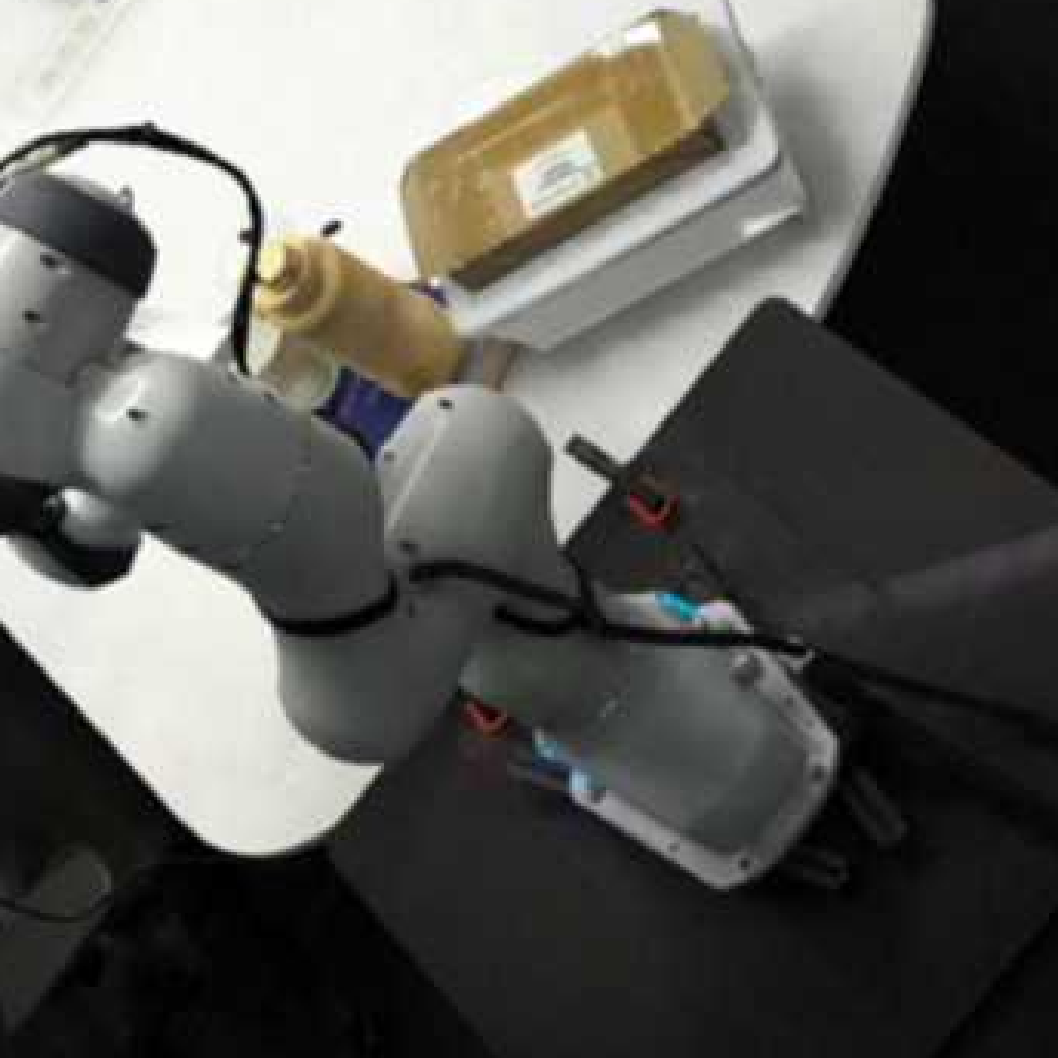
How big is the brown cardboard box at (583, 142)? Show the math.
Actual span ≈ 31.5 cm
Opposite edges: (409, 242), (719, 64)
Apparent span = √((719 - 409)² + (242 - 64)²) = 357 px
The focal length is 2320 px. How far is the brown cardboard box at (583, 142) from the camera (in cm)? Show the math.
Distance = focal length × actual span / apparent span = 2320 × 31.5 / 357 = 204.7 cm
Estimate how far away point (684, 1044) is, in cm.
168.7
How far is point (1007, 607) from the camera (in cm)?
165.6
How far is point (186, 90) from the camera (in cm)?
259.3
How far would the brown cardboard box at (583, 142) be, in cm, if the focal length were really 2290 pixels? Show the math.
Distance = focal length × actual span / apparent span = 2290 × 31.5 / 357 = 202.1 cm
